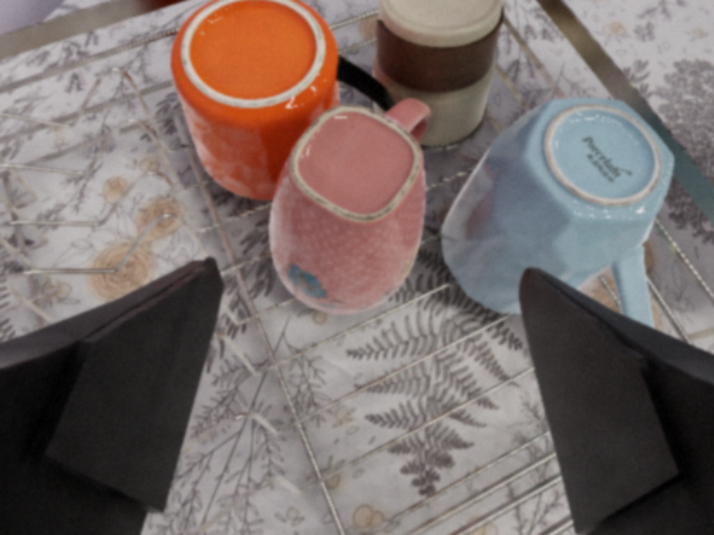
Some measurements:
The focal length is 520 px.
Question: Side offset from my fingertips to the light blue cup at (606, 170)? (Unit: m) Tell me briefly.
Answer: Around 0.096 m to the right.

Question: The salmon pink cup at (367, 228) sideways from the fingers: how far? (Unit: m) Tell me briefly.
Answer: 0.002 m to the right, approximately.

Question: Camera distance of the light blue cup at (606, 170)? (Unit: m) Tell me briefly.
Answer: Depth: 0.204 m.

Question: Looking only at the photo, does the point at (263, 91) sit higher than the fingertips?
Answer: Yes.

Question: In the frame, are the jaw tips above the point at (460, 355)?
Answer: Yes.

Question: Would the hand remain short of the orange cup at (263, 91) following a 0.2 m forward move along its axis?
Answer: No

